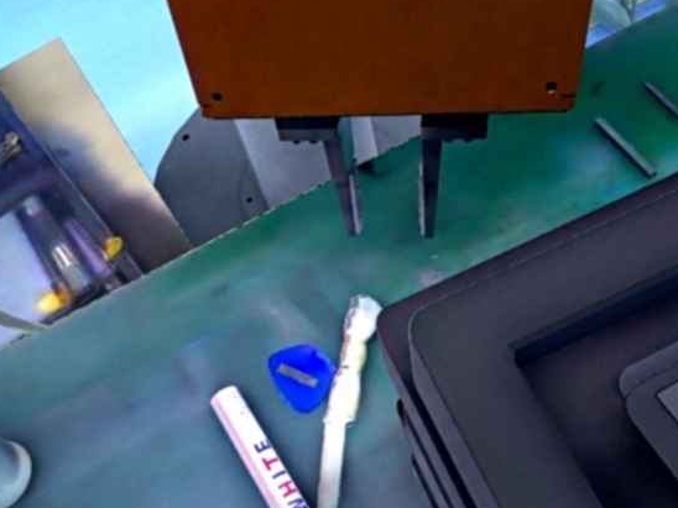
Question: What's the camera's distance to the surface at x=270, y=344? Tell me briefly.
Answer: I'd estimate 34.8 centimetres.

Question: I'd like the distance from the camera to the gray rectangular rod near x=613, y=137. Tell me briefly.
Answer: That's 37.4 centimetres.

Question: Please compute the straight-line distance between the flat panel near x=72, y=225 and the gray rectangular rod near x=613, y=137. Tell me briefly.
Answer: Close to 50.0 centimetres.

Question: Tell me the distance from the viewpoint to the white marker near x=281, y=487. Tell me briefly.
Answer: It's roughly 29.6 centimetres from the lens.

Question: If you stretched a string from the blue plastic pick near x=297, y=399 straight to the white marker near x=281, y=487, how long would it be? Tell me briefly.
Answer: Around 4.9 centimetres.

Question: Please tell me the depth of the blue plastic pick near x=297, y=399 as seen from the camera. Tell me briefly.
Answer: About 32.9 centimetres from the camera.

Question: What depth does the camera see the flat panel near x=72, y=225 at? Tell me briefly.
Answer: Maybe 59.6 centimetres.

